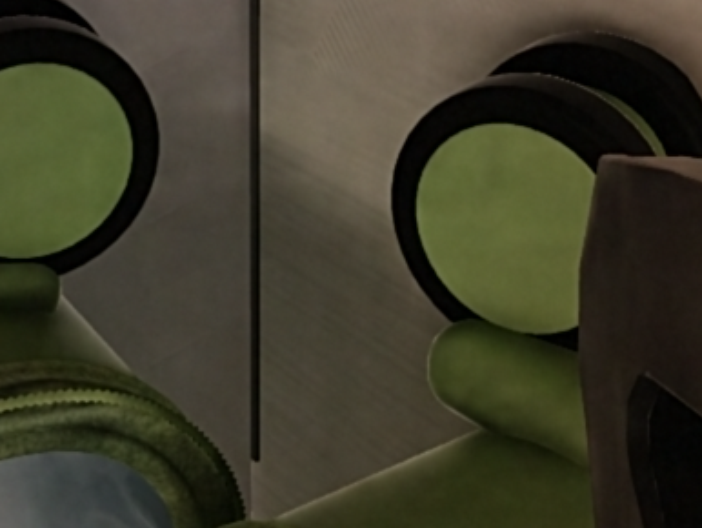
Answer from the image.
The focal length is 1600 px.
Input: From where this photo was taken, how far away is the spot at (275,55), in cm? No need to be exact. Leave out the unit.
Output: 43
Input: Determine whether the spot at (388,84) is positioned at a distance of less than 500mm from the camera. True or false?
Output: True
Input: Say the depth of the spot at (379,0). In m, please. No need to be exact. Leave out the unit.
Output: 0.39
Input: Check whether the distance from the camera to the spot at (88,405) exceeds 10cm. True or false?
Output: True
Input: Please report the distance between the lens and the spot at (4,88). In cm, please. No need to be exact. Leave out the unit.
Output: 32
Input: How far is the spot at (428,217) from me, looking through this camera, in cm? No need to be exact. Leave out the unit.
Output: 32
